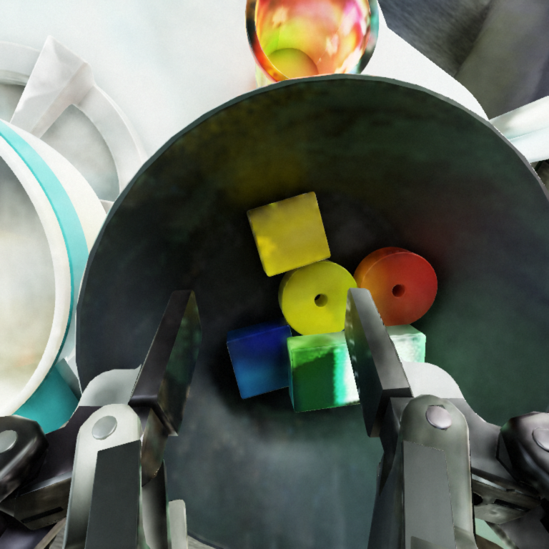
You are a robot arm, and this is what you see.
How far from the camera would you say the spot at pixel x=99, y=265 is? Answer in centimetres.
~10 cm
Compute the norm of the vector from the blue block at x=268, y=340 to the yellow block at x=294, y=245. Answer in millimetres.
~45 mm
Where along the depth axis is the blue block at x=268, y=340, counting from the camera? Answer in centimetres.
~15 cm
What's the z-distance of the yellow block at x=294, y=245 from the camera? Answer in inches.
~6 in
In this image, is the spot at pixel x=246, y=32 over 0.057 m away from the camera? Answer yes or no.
yes
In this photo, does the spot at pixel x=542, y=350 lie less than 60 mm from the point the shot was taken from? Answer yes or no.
no
